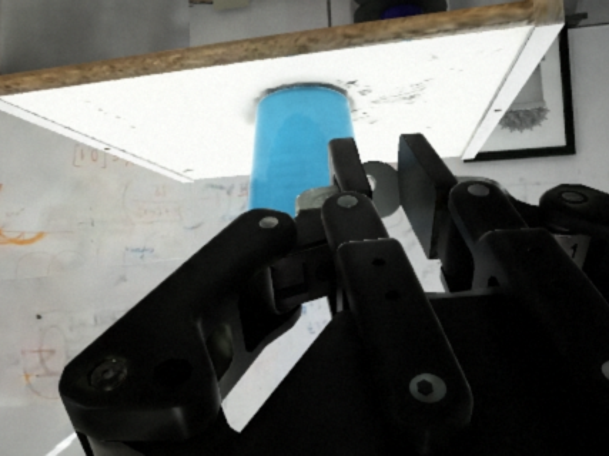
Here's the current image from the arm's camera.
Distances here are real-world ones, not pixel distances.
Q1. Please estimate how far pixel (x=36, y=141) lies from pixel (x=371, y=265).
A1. Roughly 166.9 cm

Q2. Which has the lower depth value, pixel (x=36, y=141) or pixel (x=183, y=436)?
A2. Pixel (x=183, y=436)

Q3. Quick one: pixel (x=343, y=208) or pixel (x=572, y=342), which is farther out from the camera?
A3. Pixel (x=343, y=208)

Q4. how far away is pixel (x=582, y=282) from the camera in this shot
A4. Roughly 8.4 cm

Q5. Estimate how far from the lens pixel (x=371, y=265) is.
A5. Roughly 9.0 cm

